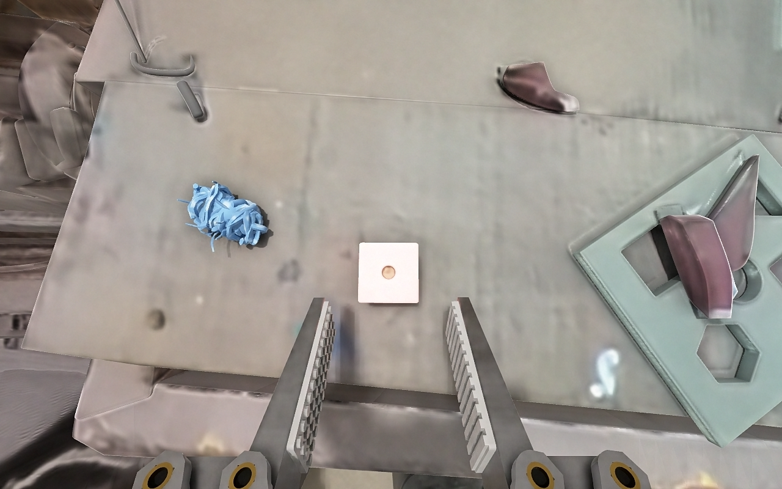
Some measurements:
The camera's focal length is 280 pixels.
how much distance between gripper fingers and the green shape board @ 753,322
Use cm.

Roughly 20.3 cm

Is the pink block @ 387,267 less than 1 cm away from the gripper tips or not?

No

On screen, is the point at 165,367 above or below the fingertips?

Below

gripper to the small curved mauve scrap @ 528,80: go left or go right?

Right

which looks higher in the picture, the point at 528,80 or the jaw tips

The point at 528,80

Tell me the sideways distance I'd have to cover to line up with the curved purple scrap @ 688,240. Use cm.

15.8 cm right

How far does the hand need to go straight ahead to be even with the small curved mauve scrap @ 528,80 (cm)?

Roughly 11.8 cm

